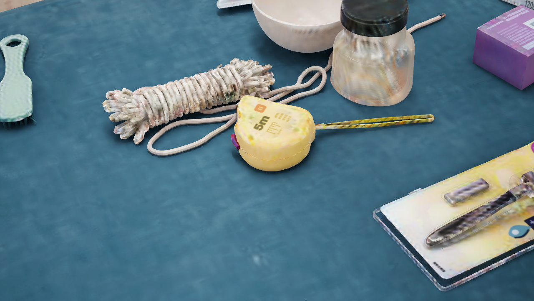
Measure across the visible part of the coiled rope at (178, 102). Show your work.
Physical size ≈ 17.0 cm
Edges: (111, 120), (274, 78)
Apparent size = √((274 - 111)² + (120 - 78)²) = 168 px
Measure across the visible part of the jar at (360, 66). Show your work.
Physical size ≈ 8.0 cm
Edges: (332, 66), (413, 66)
Apparent size = 413 - 332 = 81 px
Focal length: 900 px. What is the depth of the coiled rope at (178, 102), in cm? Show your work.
Distance = focal length × physical size / apparent size = 900 × 17.0 / 168 = 91.1 cm
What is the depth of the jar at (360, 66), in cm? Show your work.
Distance = focal length × physical size / apparent size = 900 × 8.0 / 81 = 88.9 cm
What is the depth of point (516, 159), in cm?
81.9
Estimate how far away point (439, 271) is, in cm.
72.2
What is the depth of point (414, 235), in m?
0.752
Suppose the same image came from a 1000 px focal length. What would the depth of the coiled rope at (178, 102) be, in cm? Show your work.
Distance = focal length × physical size / apparent size = 1000 × 17.0 / 168 = 101.2 cm
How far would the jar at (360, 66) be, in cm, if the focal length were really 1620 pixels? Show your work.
Distance = focal length × physical size / apparent size = 1620 × 8.0 / 81 = 160.0 cm
